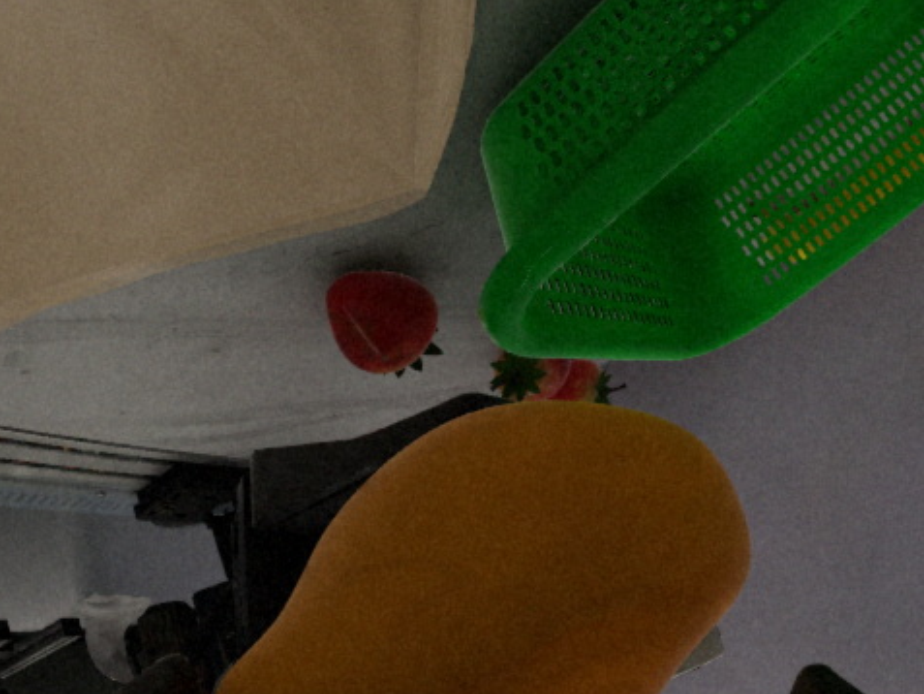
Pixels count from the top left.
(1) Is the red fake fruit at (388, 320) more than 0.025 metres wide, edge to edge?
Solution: Yes
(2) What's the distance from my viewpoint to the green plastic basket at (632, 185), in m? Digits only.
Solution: 0.224
